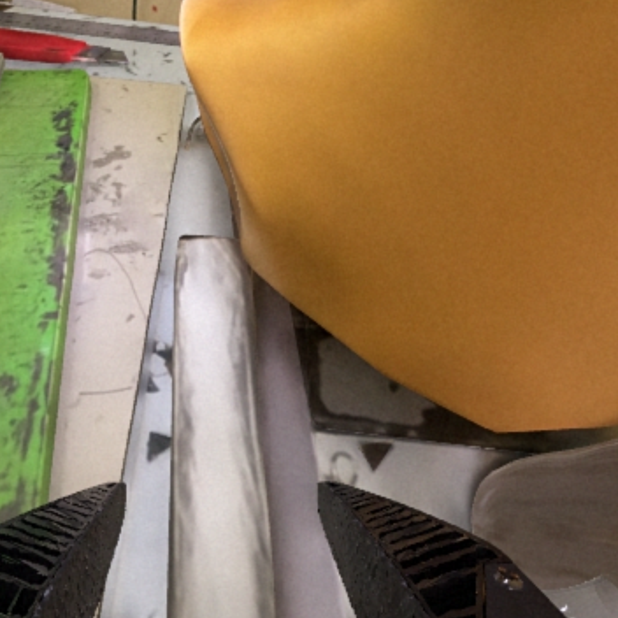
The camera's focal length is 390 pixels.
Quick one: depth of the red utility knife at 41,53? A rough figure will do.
roughly 26 centimeters
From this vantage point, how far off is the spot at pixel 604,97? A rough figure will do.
roughly 9 centimeters
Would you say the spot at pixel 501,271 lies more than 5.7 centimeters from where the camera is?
yes
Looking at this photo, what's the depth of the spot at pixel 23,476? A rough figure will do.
roughly 16 centimeters
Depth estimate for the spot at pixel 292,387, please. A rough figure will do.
roughly 23 centimeters
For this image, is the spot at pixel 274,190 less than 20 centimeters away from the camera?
yes
